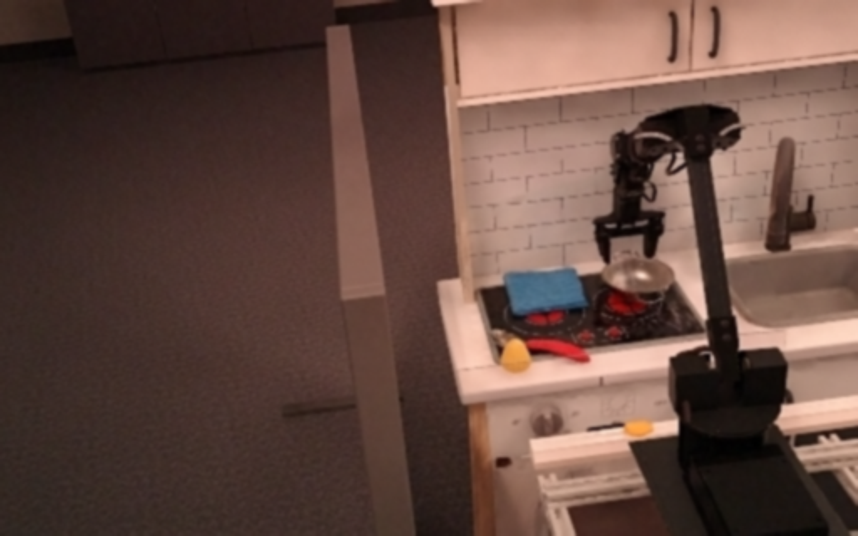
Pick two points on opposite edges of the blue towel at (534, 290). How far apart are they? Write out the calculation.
Actual span ≈ 10.3 cm
Opposite edges: (507, 294), (581, 284)
Span in pixels = √((581 - 507)² + (294 - 284)²) = 75 px
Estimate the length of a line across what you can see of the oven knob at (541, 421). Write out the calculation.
Actual span ≈ 4.1 cm
Opposite edges: (529, 421), (562, 421)
Span in pixels = 562 - 529 = 33 px
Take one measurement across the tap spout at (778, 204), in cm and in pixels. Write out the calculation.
Actual span ≈ 14.3 cm
Opposite edges: (774, 246), (787, 137)
Span in pixels = √((787 - 774)² + (246 - 137)²) = 110 px
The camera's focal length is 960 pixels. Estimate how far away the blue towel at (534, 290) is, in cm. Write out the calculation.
Distance = focal length × actual span / span in pixels = 960 × 10.3 / 75 = 131.8 cm
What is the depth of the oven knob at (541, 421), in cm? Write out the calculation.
Distance = focal length × actual span / span in pixels = 960 × 4.1 / 33 = 119.3 cm
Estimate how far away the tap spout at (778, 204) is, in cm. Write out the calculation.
Distance = focal length × actual span / span in pixels = 960 × 14.3 / 110 = 124.8 cm
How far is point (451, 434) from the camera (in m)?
2.097
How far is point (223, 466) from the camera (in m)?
2.068
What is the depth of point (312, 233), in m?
3.038
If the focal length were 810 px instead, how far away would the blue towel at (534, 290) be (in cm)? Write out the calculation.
Distance = focal length × actual span / span in pixels = 810 × 10.3 / 75 = 111.2 cm
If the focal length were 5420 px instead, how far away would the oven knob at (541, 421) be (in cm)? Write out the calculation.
Distance = focal length × actual span / span in pixels = 5420 × 4.1 / 33 = 673.4 cm
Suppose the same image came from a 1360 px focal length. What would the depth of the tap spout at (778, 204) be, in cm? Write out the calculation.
Distance = focal length × actual span / span in pixels = 1360 × 14.3 / 110 = 176.8 cm
